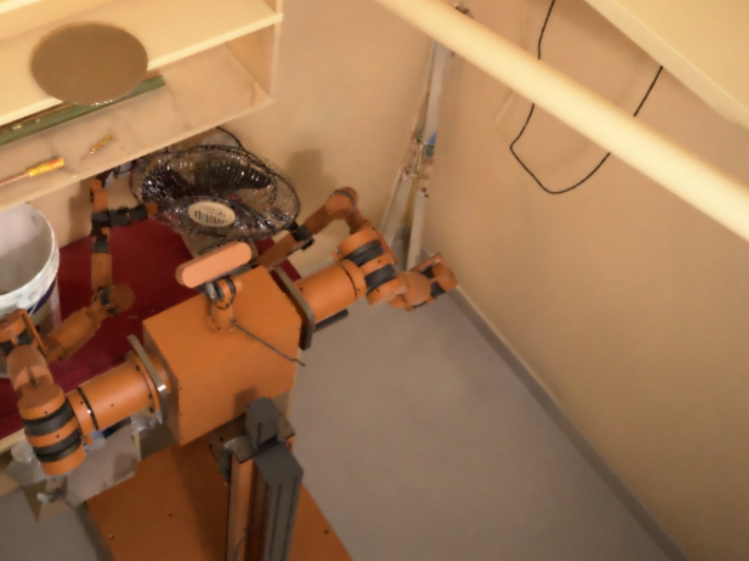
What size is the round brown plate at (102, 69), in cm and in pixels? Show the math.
Real size ~ 25.4 cm
Edge pixels: (31, 64), (147, 64)
Size in the image = 147 - 31 = 116 px
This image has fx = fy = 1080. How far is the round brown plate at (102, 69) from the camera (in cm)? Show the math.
Distance = focal length * real size / size in the image = 1080 * 25.4 / 116 = 236.5 cm
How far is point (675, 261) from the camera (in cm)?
285.5
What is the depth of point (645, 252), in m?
2.949
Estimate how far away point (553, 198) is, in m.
3.226
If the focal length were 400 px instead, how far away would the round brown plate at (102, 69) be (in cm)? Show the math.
Distance = focal length * real size / size in the image = 400 * 25.4 / 116 = 87.6 cm
